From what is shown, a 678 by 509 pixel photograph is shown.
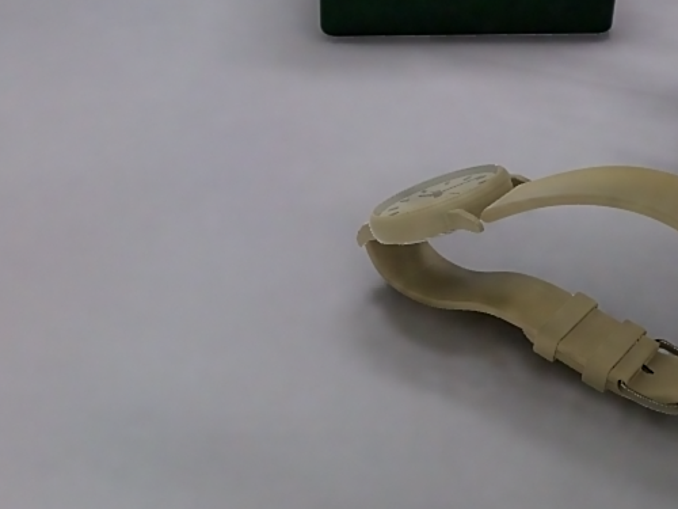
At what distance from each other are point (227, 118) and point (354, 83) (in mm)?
47

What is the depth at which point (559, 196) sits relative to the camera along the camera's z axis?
18.7cm

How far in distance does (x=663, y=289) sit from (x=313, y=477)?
3.77 inches

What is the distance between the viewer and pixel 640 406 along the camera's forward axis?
7.80 inches

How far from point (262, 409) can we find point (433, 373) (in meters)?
0.035

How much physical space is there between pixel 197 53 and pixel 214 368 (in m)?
0.176

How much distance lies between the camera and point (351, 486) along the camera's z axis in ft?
0.598

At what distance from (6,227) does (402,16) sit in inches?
6.52

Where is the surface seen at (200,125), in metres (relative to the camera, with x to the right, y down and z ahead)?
(-0.041, -0.038, 0.308)

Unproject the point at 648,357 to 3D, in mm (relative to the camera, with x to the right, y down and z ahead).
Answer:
(61, 20, 203)

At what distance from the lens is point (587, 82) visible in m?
0.333

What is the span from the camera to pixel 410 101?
0.321 meters

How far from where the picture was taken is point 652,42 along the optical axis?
1.188 feet

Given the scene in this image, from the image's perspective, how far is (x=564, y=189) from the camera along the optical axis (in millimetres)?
189

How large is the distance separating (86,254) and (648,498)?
0.140 m

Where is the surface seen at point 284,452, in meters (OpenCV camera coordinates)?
(-0.010, 0.036, 0.190)

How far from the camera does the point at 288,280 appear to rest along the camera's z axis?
0.237 metres

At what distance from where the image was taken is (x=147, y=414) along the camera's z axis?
7.85 inches
